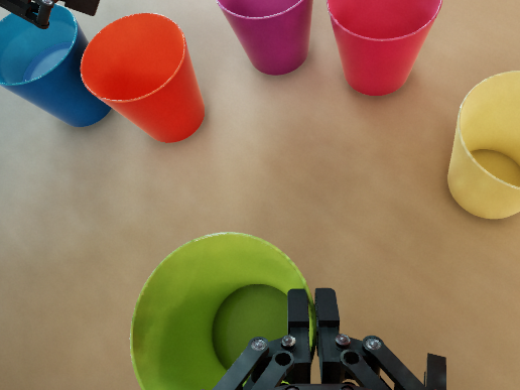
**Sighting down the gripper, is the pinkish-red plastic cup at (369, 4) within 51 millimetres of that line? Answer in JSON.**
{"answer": false}

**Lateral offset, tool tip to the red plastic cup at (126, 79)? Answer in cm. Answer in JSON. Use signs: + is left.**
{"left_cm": 13.5}

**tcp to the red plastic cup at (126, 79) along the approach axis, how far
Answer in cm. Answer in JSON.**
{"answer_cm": 19.6}

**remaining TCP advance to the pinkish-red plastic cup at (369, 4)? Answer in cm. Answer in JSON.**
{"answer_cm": 21.2}

